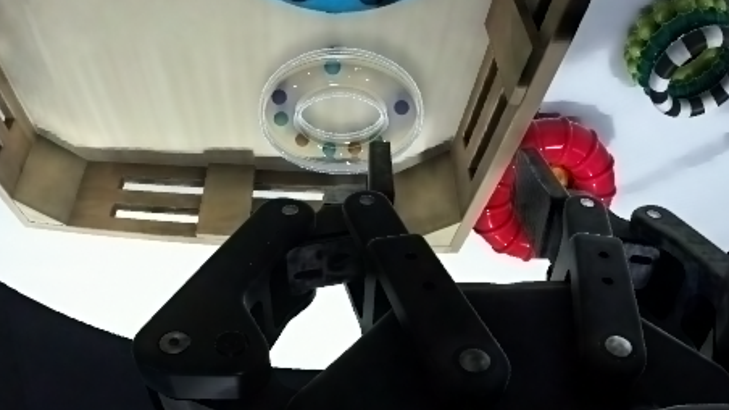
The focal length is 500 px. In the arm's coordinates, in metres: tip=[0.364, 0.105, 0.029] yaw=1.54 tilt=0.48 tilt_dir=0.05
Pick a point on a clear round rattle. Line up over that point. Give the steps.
Clear round rattle: pixel (374, 73)
Spot straight below the gripper: (426, 19)
Error right in the image ≈ -0.023 m
Error up in the image ≈ -0.018 m
Image right, in the arm's axes = (cos(yaw), sin(yaw)) = (cos(1.54), sin(1.54)) = (0.031, 1.000)
Image up, in the arm's axes = (-sin(yaw), cos(yaw)) = (-1.000, 0.031)
Move = error right × image right + error up × image up = -0.023 × (0.031, 1.000) + (-0.018) × (-1.000, 0.031) = (0.017, -0.024) m
Target = tip + move = (0.364, 0.105) + (0.017, -0.024) = (0.381, 0.081) m
Length of the move = √(0.017² + (-0.024)²) = 0.029 m
Lined up to begin with (within 0.02 m)? 0.029 ≥ 0.02, so no
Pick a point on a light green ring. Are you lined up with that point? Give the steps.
Light green ring: pixel (704, 2)
Spot straight below the gripper: (426, 19)
Error right in the image ≈ 0.134 m
Error up in the image ≈ 0.030 m
Image right, in the arm's axes = (cos(yaw), sin(yaw)) = (cos(1.54), sin(1.54)) = (0.031, 1.000)
Image up, in the arm's axes = (-sin(yaw), cos(yaw)) = (-1.000, 0.031)
Move = error right × image right + error up × image up = 0.134 × (0.031, 1.000) + 0.030 × (-1.000, 0.031) = (-0.026, 0.135) m
Target = tip + move = (0.364, 0.105) + (-0.026, 0.135) = (0.338, 0.240) m
Length of the move = √((-0.026)² + 0.135²) = 0.137 m
Lined up (within 0.02 m)? 0.137 ≥ 0.02, so no
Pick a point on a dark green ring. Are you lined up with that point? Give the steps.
Dark green ring: pixel (650, 54)
Spot straight below the gripper: (426, 19)
Error right in the image ≈ 0.110 m
Error up in the image ≈ 0.001 m
Image right, in the arm's axes = (cos(yaw), sin(yaw)) = (cos(1.54), sin(1.54)) = (0.031, 1.000)
Image up, in the arm's axes = (-sin(yaw), cos(yaw)) = (-1.000, 0.031)
Move = error right × image right + error up × image up = 0.110 × (0.031, 1.000) + 0.001 × (-1.000, 0.031) = (0.002, 0.110) m
Target = tip + move = (0.364, 0.105) + (0.002, 0.110) = (0.366, 0.215) m
Length of the move = √(0.002² + 0.110²) = 0.110 m
Lined up (within 0.02 m)? 0.110 ≥ 0.02, so no
